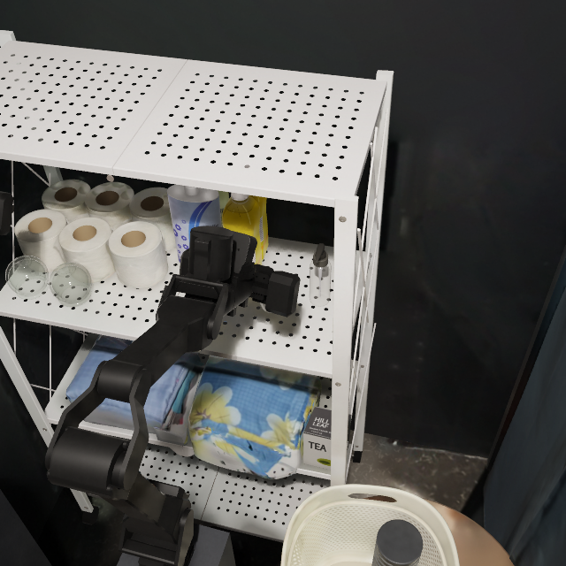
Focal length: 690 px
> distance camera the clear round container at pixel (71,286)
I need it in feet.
4.2
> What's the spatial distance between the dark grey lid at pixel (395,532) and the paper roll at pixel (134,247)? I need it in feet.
2.3
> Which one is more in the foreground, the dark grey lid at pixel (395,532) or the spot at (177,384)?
dark grey lid at pixel (395,532)
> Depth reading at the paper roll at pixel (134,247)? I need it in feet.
4.3
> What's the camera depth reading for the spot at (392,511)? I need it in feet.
4.0
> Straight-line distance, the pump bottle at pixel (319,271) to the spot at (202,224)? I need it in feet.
0.8
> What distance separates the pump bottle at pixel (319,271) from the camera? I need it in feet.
4.1
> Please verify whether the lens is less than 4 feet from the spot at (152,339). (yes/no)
Yes
